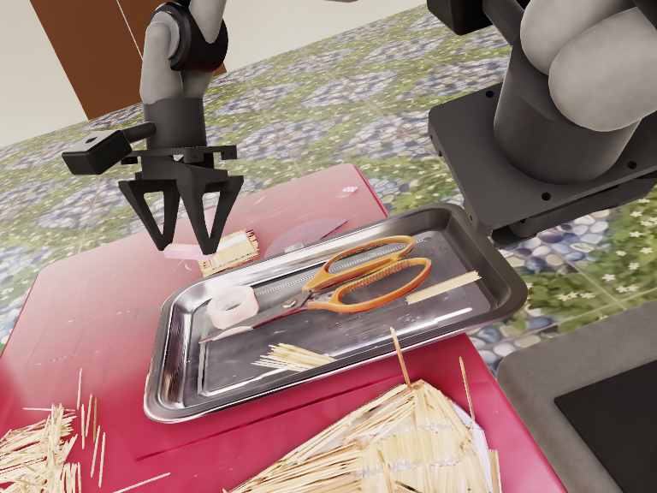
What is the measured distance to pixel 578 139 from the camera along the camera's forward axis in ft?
0.808

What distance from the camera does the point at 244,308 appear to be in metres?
0.598

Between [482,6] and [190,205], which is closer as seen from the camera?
[482,6]

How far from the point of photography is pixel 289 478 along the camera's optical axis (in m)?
0.419

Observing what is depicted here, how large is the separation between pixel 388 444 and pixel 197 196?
0.926 ft

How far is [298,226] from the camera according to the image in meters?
0.749

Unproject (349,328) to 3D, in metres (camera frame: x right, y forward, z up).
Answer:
(0.018, 0.550, -0.069)

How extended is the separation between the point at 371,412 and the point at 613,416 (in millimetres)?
464

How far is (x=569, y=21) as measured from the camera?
23.0 cm

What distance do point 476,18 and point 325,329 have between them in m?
0.314

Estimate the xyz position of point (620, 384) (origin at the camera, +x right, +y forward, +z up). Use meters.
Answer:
(0.370, 0.824, -0.175)

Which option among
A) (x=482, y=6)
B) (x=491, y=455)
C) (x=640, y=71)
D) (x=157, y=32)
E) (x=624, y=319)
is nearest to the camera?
(x=640, y=71)

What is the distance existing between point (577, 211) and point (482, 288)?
0.251 meters

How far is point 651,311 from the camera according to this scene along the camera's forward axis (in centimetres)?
93.0

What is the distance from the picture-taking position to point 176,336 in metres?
0.605

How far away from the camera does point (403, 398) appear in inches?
17.80

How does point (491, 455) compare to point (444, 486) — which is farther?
point (444, 486)
